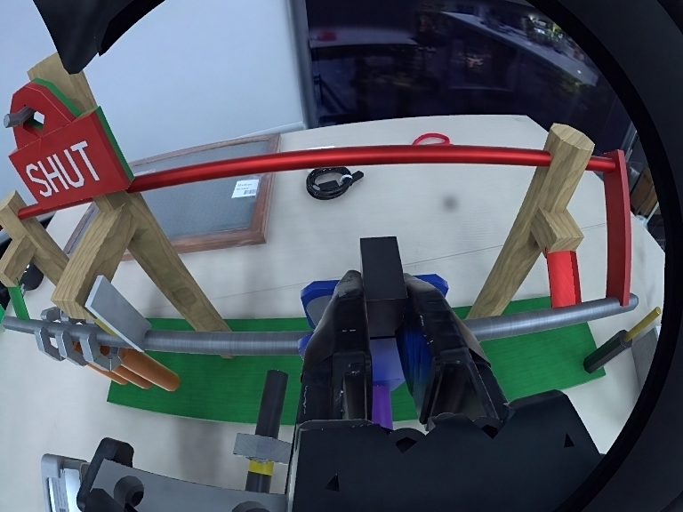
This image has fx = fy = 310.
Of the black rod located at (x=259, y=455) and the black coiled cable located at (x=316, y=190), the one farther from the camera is the black coiled cable.
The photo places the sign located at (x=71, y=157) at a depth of 88 millimetres.
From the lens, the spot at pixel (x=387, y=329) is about 99 millimetres away.
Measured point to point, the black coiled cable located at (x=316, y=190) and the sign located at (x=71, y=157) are 337 millimetres apart.
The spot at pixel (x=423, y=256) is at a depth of 353 millimetres.
